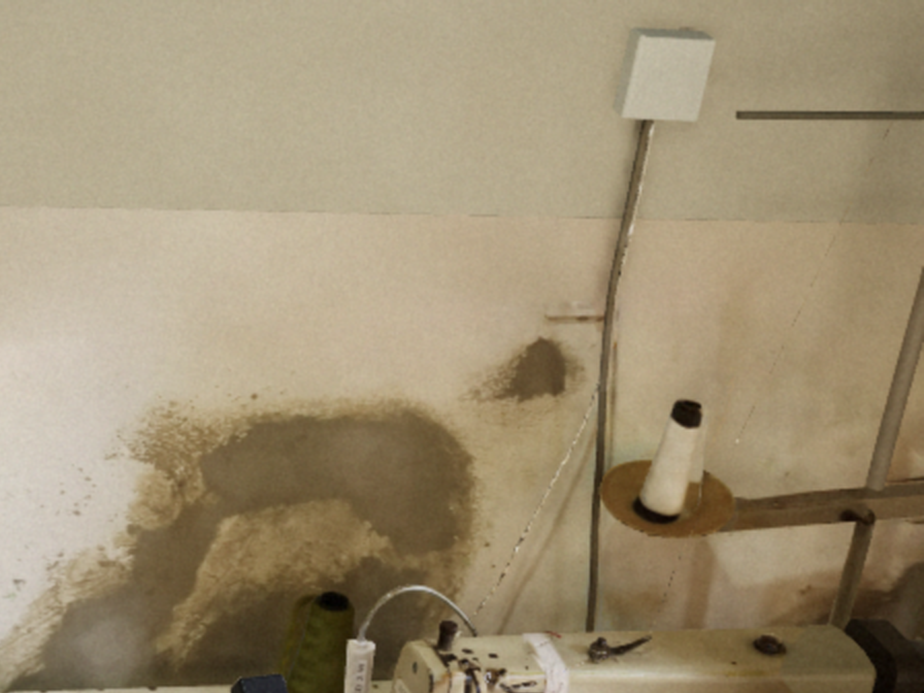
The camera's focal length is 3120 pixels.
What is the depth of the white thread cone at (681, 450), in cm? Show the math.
True size ≈ 11.3 cm
Opposite edges: (666, 513), (695, 398)
Size in the image = sqrt((695 - 666)^2 + (513 - 398)^2) = 119 px
Distance = focal length * true size / size in the image = 3120 * 11.3 / 119 = 296.3 cm
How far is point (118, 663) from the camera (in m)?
2.998
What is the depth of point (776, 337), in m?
3.095
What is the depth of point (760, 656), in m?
2.767
